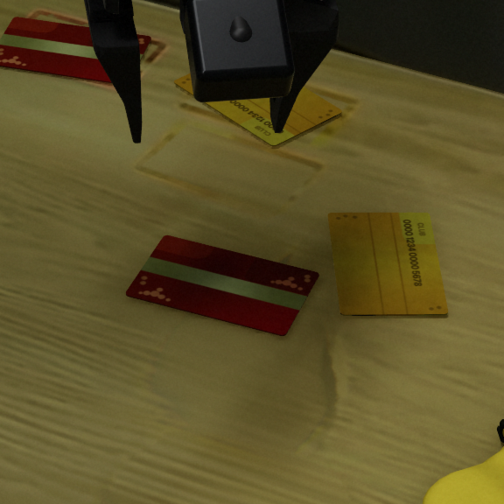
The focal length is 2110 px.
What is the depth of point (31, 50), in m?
1.250
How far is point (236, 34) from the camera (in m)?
0.886
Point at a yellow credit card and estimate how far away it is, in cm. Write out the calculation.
Location: (377, 278)
Edges: (333, 264), (439, 264)
Span in pixels = 439 − 333 = 106 px
Physical span ≈ 5.5 cm
Distance = focal length × physical span ÷ span in pixels = 2110 × 5.5 ÷ 106 = 109.5 cm
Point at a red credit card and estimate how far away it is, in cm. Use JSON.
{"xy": [47, 52], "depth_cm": 124.8}
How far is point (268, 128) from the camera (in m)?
1.191
